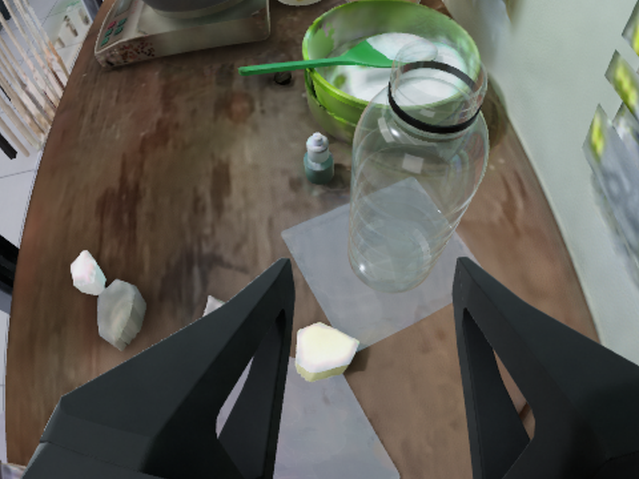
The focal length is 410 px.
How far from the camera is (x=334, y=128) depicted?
34.3 centimetres

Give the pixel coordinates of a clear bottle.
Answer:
(397,152)

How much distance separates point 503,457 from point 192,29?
458mm

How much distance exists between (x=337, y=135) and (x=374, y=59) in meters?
0.079

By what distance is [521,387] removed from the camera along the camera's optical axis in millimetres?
62

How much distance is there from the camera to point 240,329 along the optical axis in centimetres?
7.3

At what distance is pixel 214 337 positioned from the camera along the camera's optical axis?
0.069 meters

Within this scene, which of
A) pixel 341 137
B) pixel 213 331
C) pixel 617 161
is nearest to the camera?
pixel 213 331

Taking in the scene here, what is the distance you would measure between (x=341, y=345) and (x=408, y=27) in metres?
0.316

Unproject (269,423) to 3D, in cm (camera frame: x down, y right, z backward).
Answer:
(4.5, -1.3, -9.3)

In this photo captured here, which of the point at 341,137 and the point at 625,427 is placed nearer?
the point at 625,427

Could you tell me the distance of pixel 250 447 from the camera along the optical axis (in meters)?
0.090

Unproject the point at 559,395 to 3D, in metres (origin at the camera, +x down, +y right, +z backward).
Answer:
(0.023, 0.033, -0.048)

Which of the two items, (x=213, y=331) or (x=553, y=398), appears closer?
(x=553, y=398)

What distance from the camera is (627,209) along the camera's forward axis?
19.7cm

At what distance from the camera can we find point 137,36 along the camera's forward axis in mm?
388

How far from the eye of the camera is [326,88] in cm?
30.1
